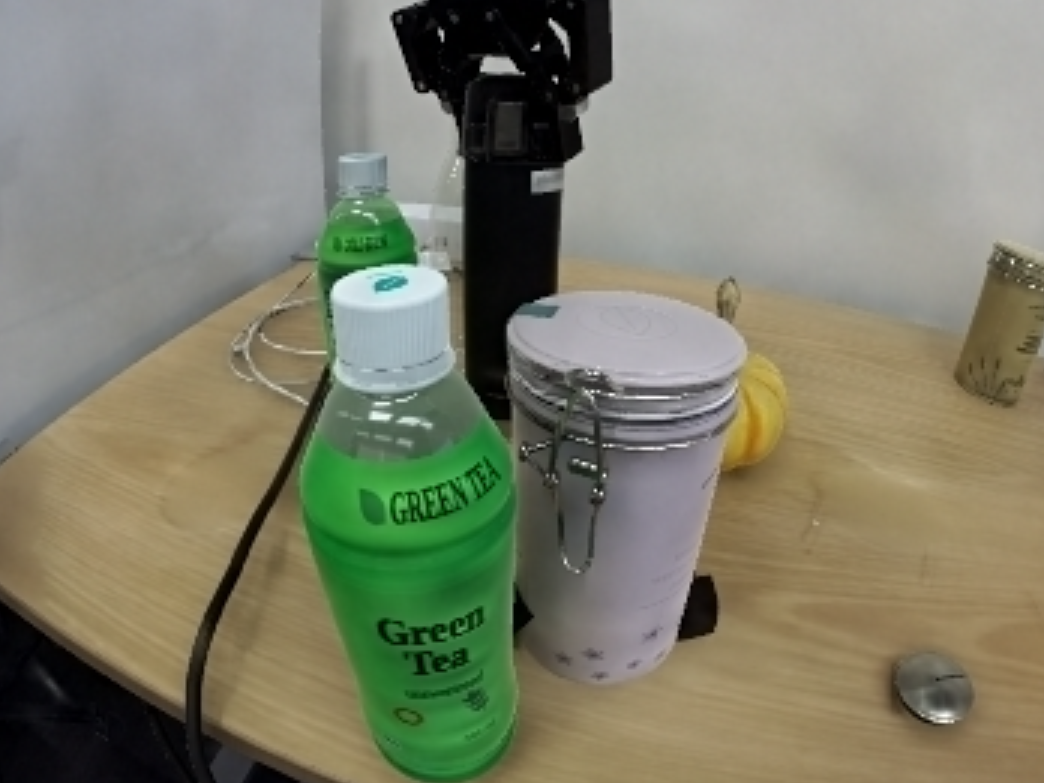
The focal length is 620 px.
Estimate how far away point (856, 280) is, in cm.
85.2
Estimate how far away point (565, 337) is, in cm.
21.4
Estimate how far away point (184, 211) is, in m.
0.576
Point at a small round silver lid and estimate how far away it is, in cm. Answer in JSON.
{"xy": [925, 679], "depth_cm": 27.7}
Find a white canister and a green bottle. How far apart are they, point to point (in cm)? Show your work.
White canister: pixel (658, 382), depth ≈ 19.5 cm
Green bottle: pixel (421, 670), depth ≈ 18.2 cm
Difference in the image plane ≈ 11.8 cm
Depth difference = 19.5 − 18.2 = 1.3 cm
Straight-line distance = √(difference in the image plane² + depth difference²) = √(11.8² + 1.3²) = 11.9 cm
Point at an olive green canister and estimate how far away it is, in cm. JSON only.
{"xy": [1033, 280], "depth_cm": 50.0}
